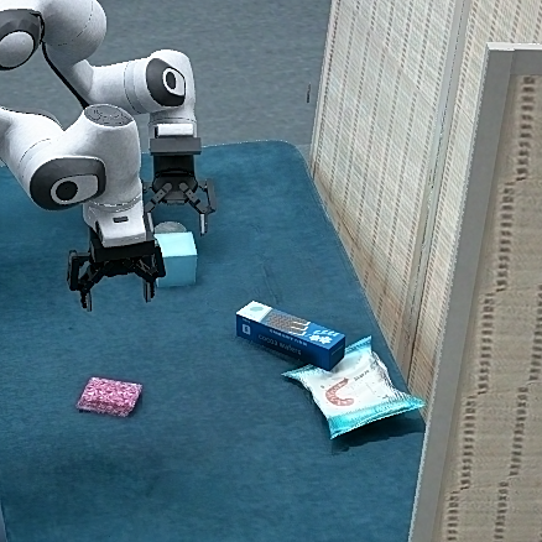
width of the blue cookie box: 0.07 m
distance from camera to the blue cookie box: 3.12 m
